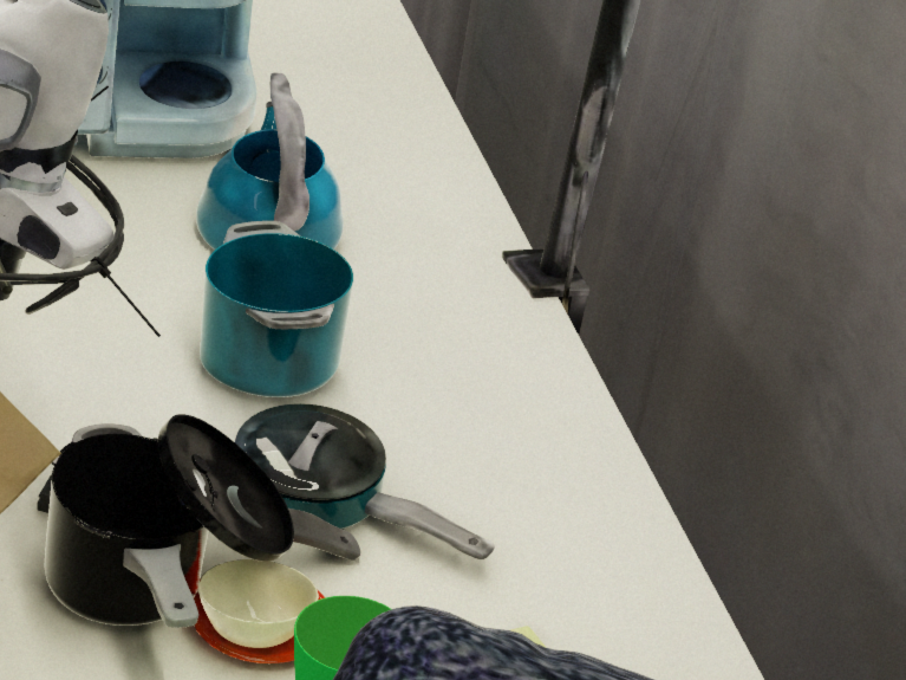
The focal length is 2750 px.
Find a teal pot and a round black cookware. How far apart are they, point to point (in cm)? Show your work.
Teal pot: pixel (262, 340), depth ≈ 208.0 cm
Round black cookware: pixel (299, 461), depth ≈ 199.3 cm
Offset in the image plane ≈ 10.1 cm
Depth offset = 208.0 − 199.3 = 8.7 cm
Straight-line distance = √(offset in the image plane² + depth offset²) = √(10.1² + 8.7²) = 13.3 cm
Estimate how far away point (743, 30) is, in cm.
248.4
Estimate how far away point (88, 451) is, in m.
1.916
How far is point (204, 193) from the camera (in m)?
2.268
